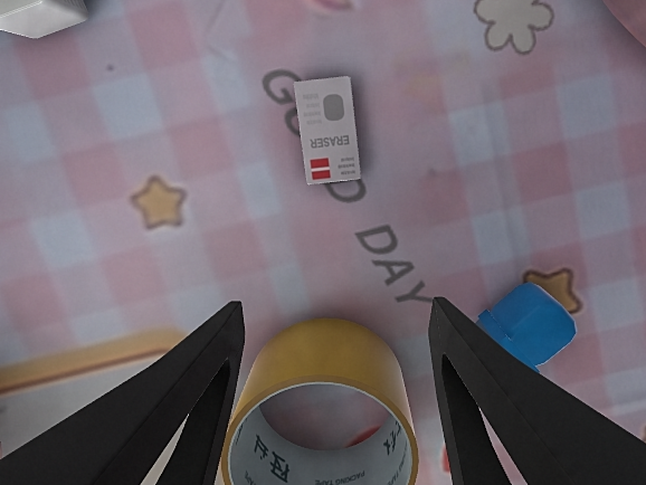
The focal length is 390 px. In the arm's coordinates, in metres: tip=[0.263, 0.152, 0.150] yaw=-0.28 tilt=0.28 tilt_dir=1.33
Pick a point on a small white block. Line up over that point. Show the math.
Small white block: at (326, 150)
Going straight down, the gripper lands at: (341, 232)
Gap right in the image ≈ -0.008 m
Gap up in the image ≈ 0.041 m
Image right, in the arm's axes = (cos(yaw), sin(yaw)) = (cos(-0.28), sin(-0.28)) = (0.961, -0.276)
Image up, in the arm's axes = (-sin(yaw), cos(yaw)) = (0.276, 0.961)
Move = gap right * image right + gap up * image up = -0.008 * (0.961, -0.276) + 0.041 * (0.276, 0.961) = (0.004, 0.042) m
Goal = tip + move = (0.263, 0.152) + (0.004, 0.042) = (0.267, 0.194) m
Distance to move = sqrt(0.004^2 + 0.042^2) = 0.042 m
Lined up already (within 0.02 m)? 0.042 >= 0.02, so no
